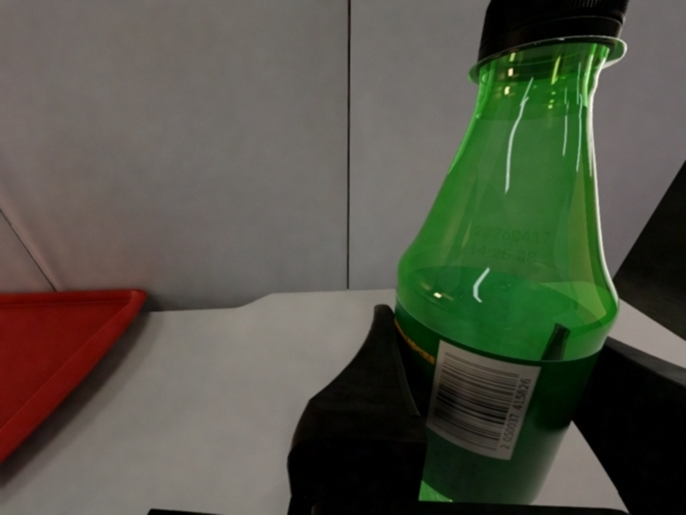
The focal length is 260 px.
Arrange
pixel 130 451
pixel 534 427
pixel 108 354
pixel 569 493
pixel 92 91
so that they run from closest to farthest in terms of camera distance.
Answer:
pixel 534 427 < pixel 569 493 < pixel 130 451 < pixel 92 91 < pixel 108 354

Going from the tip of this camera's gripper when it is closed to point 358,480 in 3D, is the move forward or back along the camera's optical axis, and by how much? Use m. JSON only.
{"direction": "back", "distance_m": 0.068}

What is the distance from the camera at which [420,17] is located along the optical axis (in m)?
0.231

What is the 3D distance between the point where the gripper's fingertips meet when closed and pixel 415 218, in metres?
0.230

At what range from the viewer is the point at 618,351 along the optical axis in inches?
3.05

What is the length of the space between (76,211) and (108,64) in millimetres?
169

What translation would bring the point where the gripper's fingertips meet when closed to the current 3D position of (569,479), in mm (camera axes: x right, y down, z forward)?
(112, 130, 71)

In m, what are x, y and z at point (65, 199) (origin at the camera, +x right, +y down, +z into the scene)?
(-0.314, -0.066, 0.292)

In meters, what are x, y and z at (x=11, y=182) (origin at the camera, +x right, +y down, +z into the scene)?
(-0.362, -0.081, 0.281)

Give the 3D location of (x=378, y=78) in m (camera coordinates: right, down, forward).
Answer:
(0.034, -0.174, 0.252)

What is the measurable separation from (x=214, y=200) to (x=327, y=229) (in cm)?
13.7

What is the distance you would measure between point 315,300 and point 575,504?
0.949 ft

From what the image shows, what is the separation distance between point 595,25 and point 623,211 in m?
0.430

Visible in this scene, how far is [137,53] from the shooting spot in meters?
0.233

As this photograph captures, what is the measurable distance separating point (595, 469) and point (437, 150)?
304 mm

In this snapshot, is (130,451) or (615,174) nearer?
(130,451)

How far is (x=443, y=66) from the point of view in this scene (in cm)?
25.0

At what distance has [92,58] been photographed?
23.3 cm

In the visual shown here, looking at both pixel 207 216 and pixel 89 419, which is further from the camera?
pixel 207 216

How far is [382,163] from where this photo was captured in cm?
29.1

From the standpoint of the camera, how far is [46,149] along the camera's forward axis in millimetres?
267

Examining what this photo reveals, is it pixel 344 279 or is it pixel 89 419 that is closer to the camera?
pixel 89 419

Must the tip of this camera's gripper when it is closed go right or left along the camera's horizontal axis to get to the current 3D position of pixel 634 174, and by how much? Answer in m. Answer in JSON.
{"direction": "right", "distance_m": 0.306}

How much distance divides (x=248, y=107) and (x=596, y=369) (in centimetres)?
31.0

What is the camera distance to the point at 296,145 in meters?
0.277

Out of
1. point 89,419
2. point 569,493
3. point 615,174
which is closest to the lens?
point 569,493

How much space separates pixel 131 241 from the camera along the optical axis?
0.321 m
